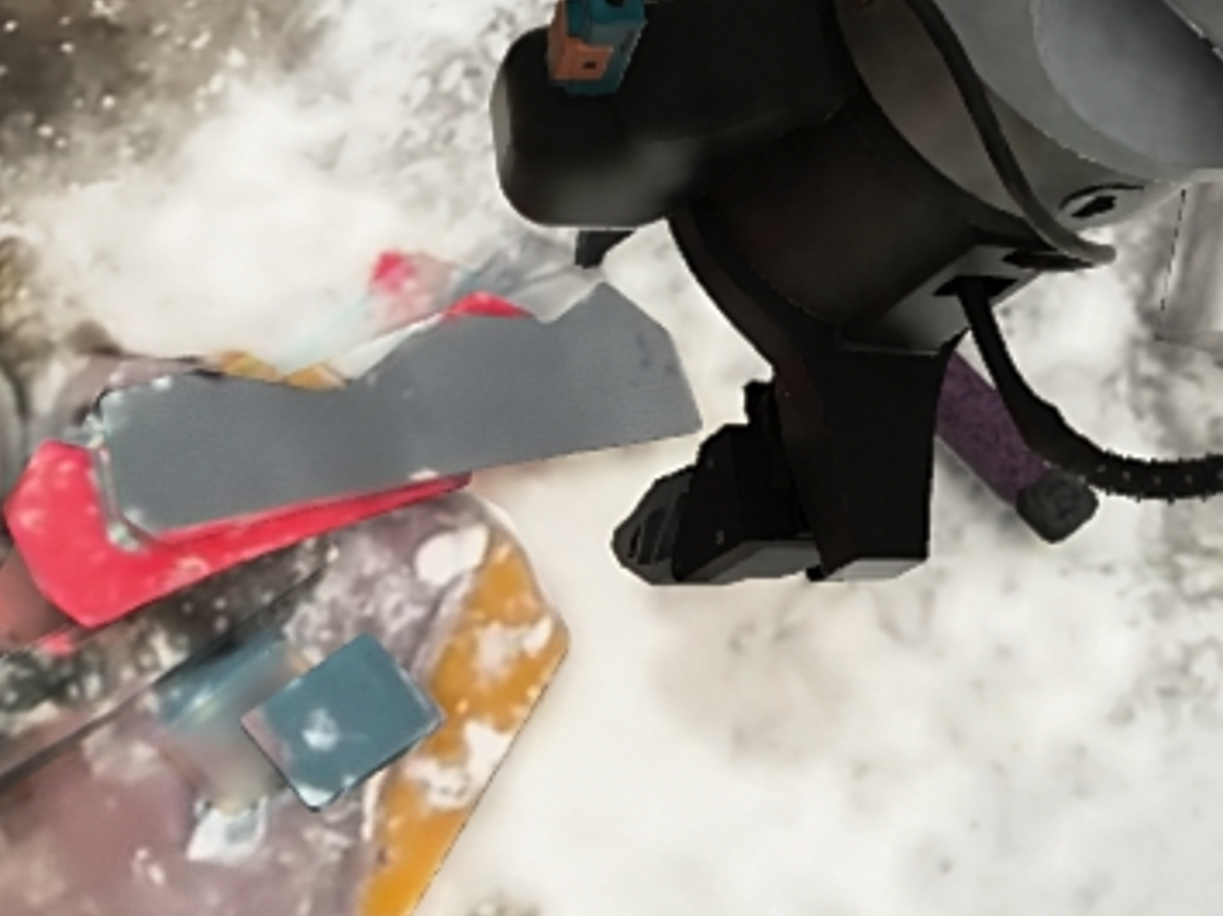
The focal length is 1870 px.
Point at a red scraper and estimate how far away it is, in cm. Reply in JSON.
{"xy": [63, 538], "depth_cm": 47.7}
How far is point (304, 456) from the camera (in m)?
0.489
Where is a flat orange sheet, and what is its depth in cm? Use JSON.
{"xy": [170, 897], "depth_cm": 45.5}
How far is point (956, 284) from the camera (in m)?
0.328
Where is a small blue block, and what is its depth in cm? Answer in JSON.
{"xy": [304, 731], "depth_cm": 46.4}
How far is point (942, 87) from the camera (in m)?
0.287
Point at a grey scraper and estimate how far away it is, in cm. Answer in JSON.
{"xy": [184, 428], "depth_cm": 49.0}
